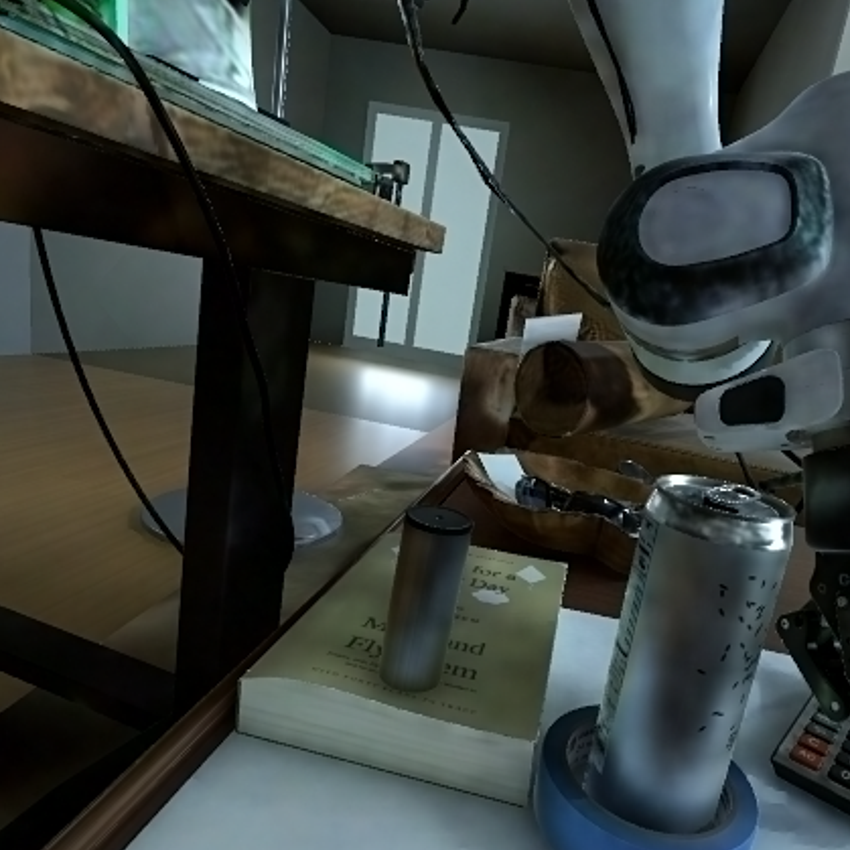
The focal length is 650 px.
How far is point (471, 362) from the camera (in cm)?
131.7
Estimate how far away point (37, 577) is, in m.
1.20
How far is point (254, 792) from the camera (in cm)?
27.1
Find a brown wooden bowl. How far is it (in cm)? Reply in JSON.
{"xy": [605, 536], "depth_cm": 55.9}
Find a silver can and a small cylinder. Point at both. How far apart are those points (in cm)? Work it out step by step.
Silver can: at (725, 554), depth ≈ 23.0 cm
Small cylinder: at (431, 571), depth ≈ 28.3 cm
Offset in the image plane ≈ 11.2 cm
Depth offset = 28.3 - 23.0 = 5.3 cm
Distance = √(offset in the image plane² + depth offset²) = √(11.2² + 5.3²) = 12.4 cm
